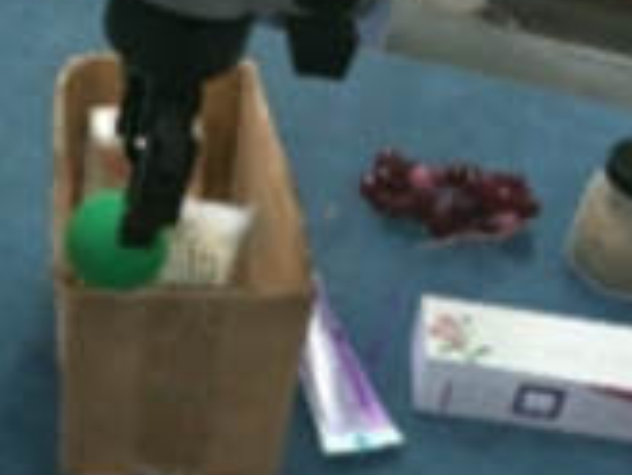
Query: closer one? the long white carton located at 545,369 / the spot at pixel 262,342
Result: The spot at pixel 262,342, it seems.
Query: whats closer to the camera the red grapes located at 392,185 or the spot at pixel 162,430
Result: The spot at pixel 162,430 is closer.
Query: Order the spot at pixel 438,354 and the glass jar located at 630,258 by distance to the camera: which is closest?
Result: Pretty sure it's the spot at pixel 438,354.
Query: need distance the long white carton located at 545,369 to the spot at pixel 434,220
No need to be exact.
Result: roughly 0.19 m
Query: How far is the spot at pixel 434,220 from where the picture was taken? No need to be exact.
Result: Close to 0.87 m.
